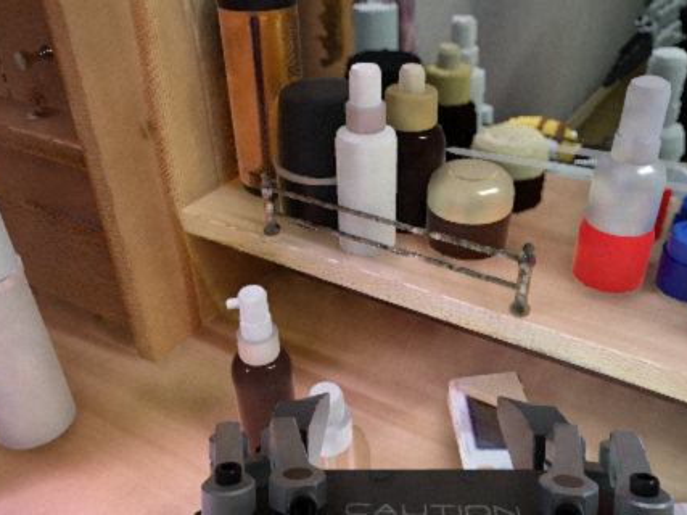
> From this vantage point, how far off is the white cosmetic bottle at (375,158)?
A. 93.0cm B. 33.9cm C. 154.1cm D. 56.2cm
B
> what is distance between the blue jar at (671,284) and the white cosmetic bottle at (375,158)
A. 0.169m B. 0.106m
A
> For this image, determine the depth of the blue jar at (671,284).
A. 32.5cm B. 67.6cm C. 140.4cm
A
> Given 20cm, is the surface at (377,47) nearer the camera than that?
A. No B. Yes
A
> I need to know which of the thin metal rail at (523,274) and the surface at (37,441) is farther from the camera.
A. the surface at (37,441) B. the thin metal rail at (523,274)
A
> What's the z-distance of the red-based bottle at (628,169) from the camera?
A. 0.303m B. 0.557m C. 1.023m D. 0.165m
A
